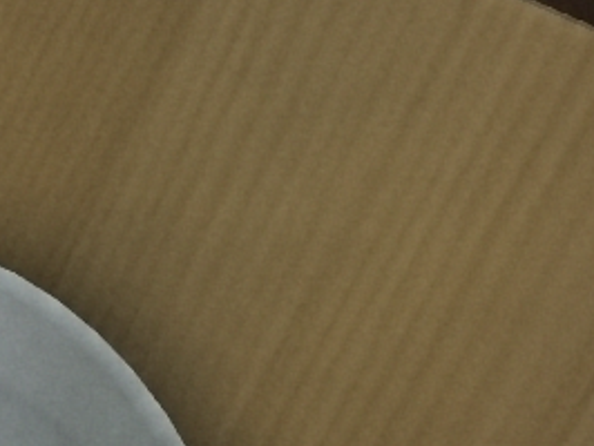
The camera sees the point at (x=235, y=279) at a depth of 166 millimeters.
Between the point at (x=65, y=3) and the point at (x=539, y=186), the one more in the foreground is the point at (x=539, y=186).
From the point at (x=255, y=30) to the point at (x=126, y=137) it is 25 millimeters.
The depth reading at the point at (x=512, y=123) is 153 millimeters.
